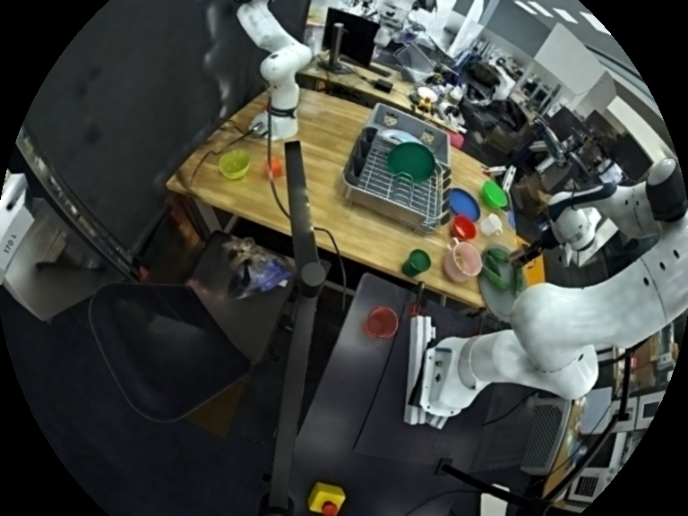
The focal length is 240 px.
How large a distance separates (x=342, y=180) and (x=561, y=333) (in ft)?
2.254

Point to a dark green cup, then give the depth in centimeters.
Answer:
(420, 259), 75.6 centimeters

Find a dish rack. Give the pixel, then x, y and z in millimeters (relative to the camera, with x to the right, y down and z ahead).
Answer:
(423, 208), at (306, -192, 881)

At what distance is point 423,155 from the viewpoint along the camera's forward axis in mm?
798

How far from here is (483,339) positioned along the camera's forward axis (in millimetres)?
435

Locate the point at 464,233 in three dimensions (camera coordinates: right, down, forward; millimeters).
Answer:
(497, -102, 903)

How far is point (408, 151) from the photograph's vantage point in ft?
2.639

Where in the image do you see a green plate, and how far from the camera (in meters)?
(399, 157), 0.833 meters

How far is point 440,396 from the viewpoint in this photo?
467 mm

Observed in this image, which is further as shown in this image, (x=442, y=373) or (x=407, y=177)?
(x=407, y=177)

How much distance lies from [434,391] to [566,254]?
597 mm

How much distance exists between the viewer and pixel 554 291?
0.252 meters

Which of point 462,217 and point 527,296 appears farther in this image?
point 462,217

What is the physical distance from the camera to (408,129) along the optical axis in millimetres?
1067

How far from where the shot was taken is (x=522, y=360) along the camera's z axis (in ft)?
1.101

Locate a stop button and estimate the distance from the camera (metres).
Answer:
(321,502), 0.367 metres

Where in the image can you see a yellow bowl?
(237, 163)

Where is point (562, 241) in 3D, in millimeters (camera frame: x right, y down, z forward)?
(695, -53, 541)

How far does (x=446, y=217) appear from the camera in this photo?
75.8cm

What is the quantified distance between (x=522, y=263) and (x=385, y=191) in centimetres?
59.2

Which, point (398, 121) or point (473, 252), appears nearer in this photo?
point (473, 252)

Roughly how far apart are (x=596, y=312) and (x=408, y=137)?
1104mm
